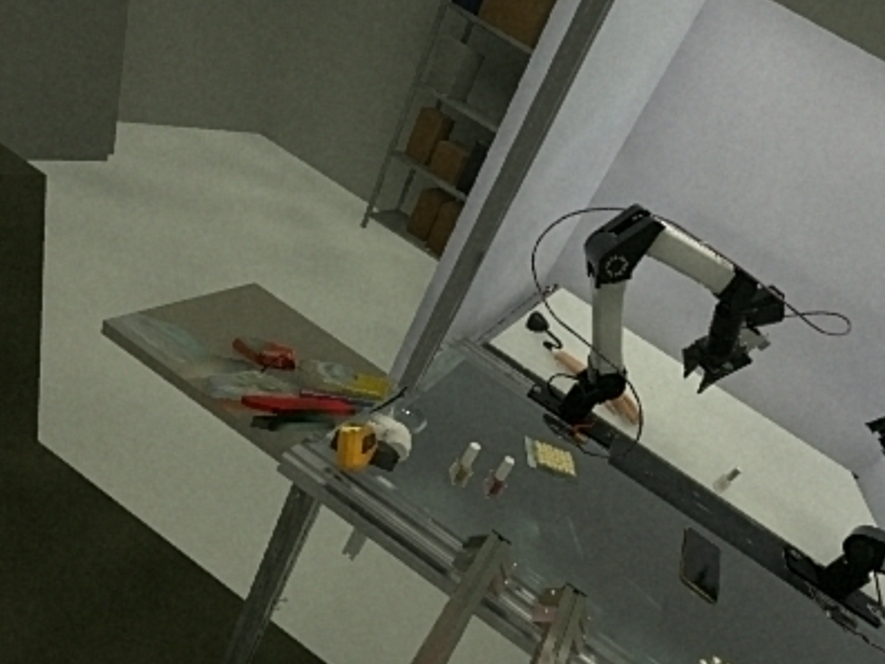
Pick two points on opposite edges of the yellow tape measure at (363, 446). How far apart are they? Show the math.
True span: about 8.7 cm
Endpoints: (328, 445), (393, 448)
Span in the image = sqrt((393 - 328)^2 + (448 - 445)^2) = 65 px
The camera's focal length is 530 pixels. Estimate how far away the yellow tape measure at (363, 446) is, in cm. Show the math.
Distance = focal length * true span / span in the image = 530 * 8.7 / 65 = 70.9 cm
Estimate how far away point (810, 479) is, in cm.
148.0
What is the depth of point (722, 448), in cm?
136.7
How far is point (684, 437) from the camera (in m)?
1.311
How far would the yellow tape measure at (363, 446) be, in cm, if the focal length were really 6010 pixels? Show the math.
Distance = focal length * true span / span in the image = 6010 * 8.7 / 65 = 804.4 cm
